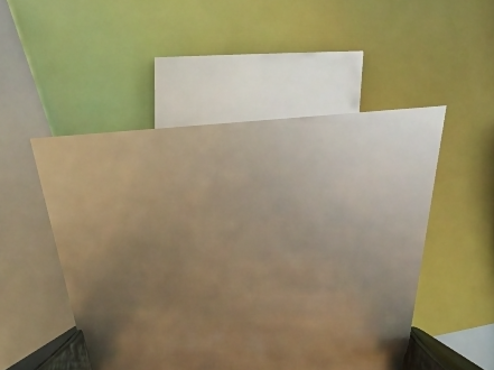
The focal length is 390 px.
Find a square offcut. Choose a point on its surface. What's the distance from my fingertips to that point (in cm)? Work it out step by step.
Where the fingertips would meet: pixel (242, 349), depth ≈ 9.7 cm
Square offcut: pixel (211, 232), depth ≈ 7.9 cm
Forward = object depth - fingertip depth = 7.9 - 9.7 = -1.8 cm
Right of the fingertips ≈ -0.7 cm
Down from the fingertips ≈ -3.0 cm
Total distance = √(forward² + right² + down²) = √((-1.8)² + (-0.7)² + (-3.0)²) = 3.6 cm
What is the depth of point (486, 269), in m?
0.161
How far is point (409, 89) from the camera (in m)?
0.150
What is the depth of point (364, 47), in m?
0.148
